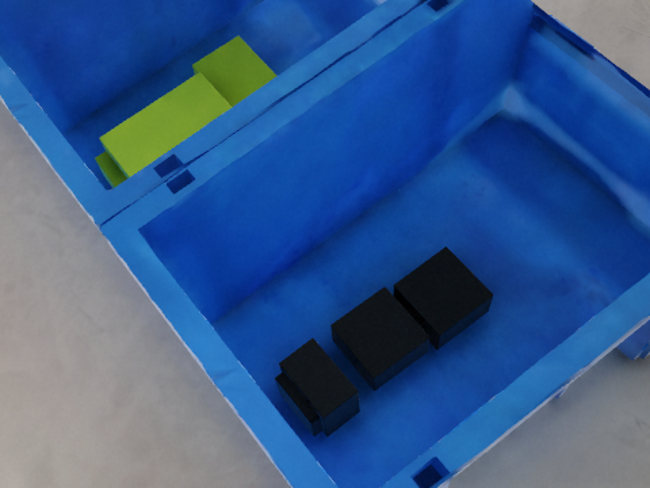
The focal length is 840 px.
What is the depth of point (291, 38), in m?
0.49
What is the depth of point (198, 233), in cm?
35.2
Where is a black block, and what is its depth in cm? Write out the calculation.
Pixel: (443, 283)
Opposite edges: (420, 265), (467, 326)
Span in the image = sqrt((467 - 420)**2 + (326 - 265)**2) = 77 px
Physical span ~ 3.5 cm
Depth = focal length * physical span / span in the image = 840 * 3.5 / 77 = 38.2 cm
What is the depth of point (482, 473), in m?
0.37
